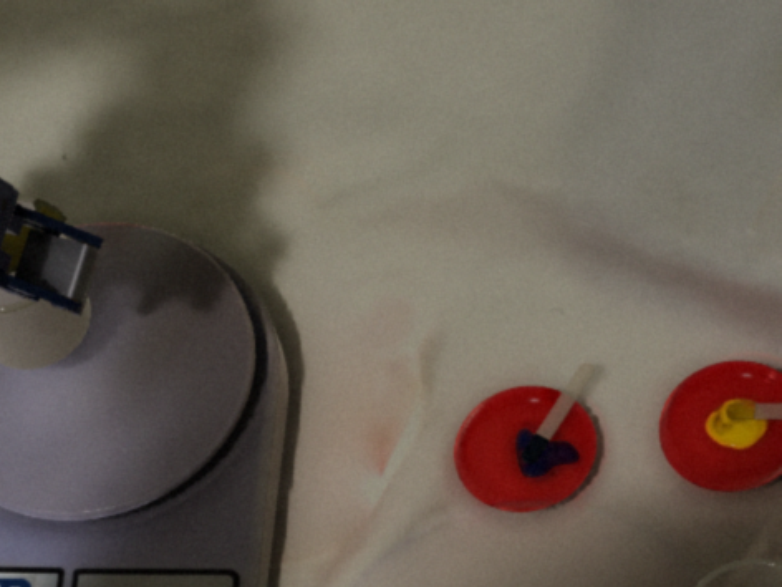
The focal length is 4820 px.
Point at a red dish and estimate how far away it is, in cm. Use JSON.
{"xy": [530, 488], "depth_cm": 200.2}
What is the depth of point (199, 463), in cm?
200.0
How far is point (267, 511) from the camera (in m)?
2.006
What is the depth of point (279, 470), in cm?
202.8
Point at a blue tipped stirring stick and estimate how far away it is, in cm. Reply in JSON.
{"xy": [564, 407], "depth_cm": 201.0}
